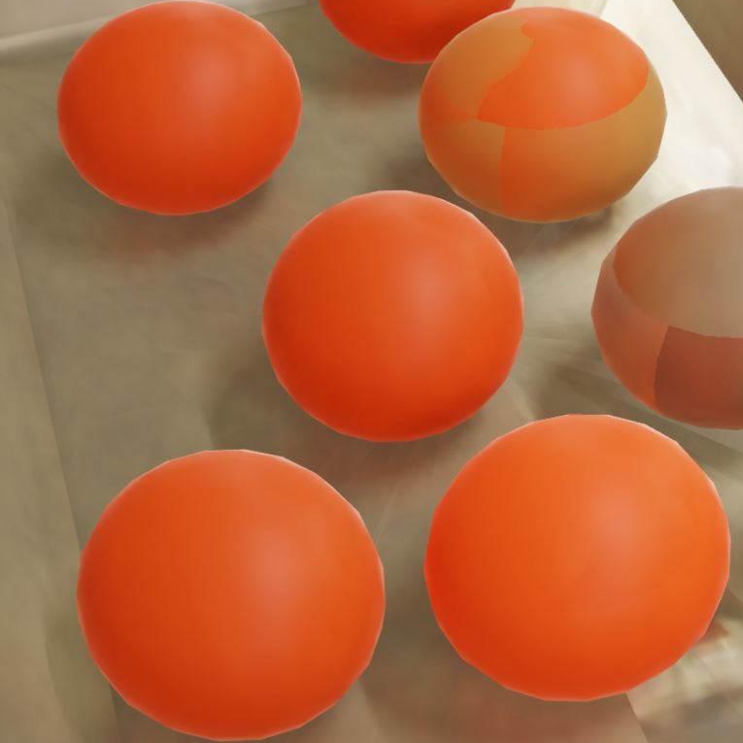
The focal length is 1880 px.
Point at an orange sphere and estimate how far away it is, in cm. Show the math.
Location: (549, 591)
Edge pixels: (425, 557), (730, 557)
Size in the image = 730 − 425 = 305 px
Real size ≈ 6.1 cm
Distance from the camera = focal length × real size / size in the image = 1880 × 6.1 / 305 = 37.6 cm
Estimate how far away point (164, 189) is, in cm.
48.2
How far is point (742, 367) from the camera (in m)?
0.413
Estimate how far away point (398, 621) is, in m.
0.412
